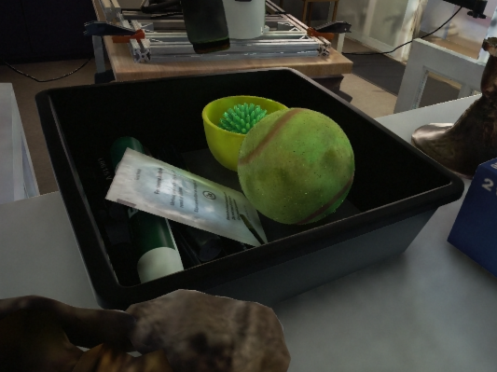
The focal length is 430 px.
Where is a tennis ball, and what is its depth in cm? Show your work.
Pixel: (316, 157)
Edges: (236, 165), (354, 165)
Apparent span = 354 - 236 = 118 px
Physical span ≈ 6.1 cm
Depth = focal length · physical span / apparent span = 430 · 6.1 / 118 = 22.2 cm
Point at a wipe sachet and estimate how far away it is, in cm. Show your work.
Pixel: (216, 215)
Edges: (115, 172), (263, 231)
Apparent span = √((263 - 115)² + (231 - 172)²) = 159 px
Physical span ≈ 7.9 cm
Depth = focal length · physical span / apparent span = 430 · 7.9 / 159 = 21.4 cm
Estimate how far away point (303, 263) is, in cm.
18.1
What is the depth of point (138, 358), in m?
0.063
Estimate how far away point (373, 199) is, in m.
0.257
